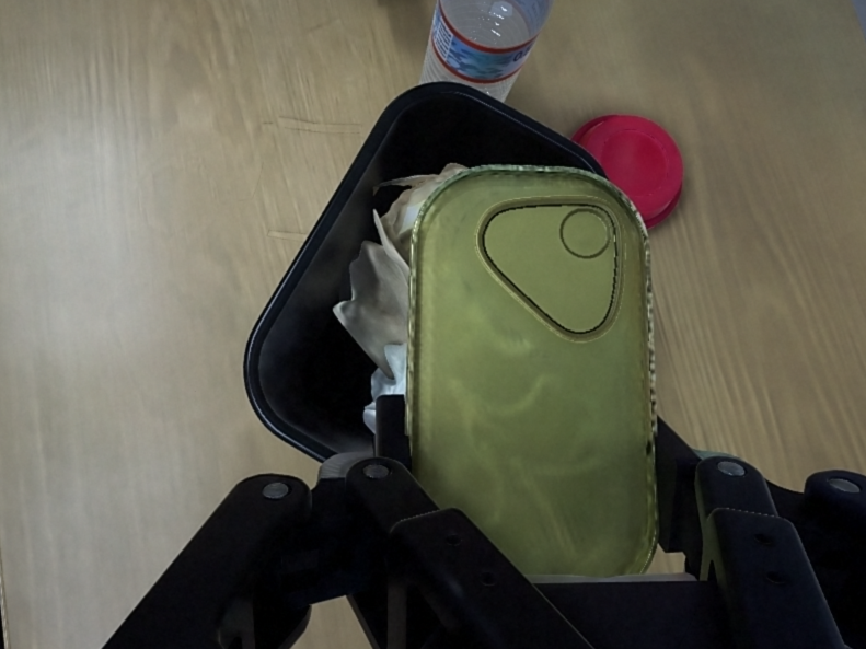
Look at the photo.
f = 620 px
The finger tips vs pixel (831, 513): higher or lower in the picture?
Higher.
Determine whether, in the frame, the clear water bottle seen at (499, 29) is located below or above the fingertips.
Above.
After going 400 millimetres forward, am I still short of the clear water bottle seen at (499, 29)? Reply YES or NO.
NO.
